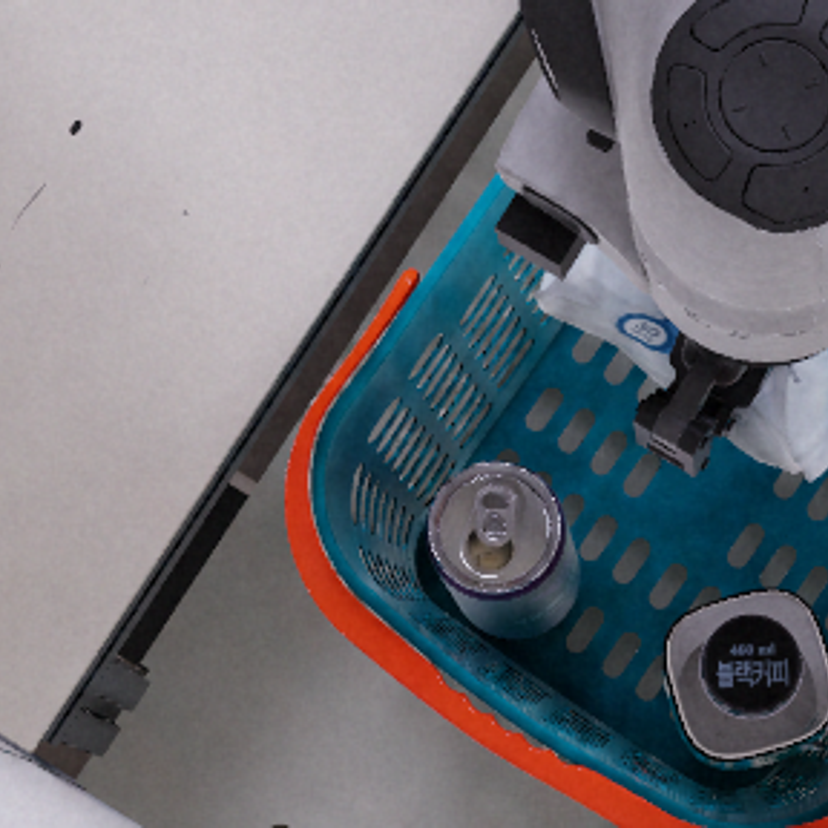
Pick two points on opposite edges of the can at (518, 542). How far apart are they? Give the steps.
Real size ≈ 5.5 cm
Opposite edges: (442, 580), (566, 519)
Size in pixels = √((566 - 442)² + (580 - 519)²) = 138 px
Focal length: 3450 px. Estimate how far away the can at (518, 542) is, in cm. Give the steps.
Depth = focal length × real size / size in pixels = 3450 × 5.5 / 138 = 137.5 cm
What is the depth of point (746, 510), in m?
1.53
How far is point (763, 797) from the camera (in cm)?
142.8
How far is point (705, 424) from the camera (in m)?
1.20
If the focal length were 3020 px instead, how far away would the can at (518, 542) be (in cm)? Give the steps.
Depth = focal length × real size / size in pixels = 3020 × 5.5 / 138 = 120.4 cm
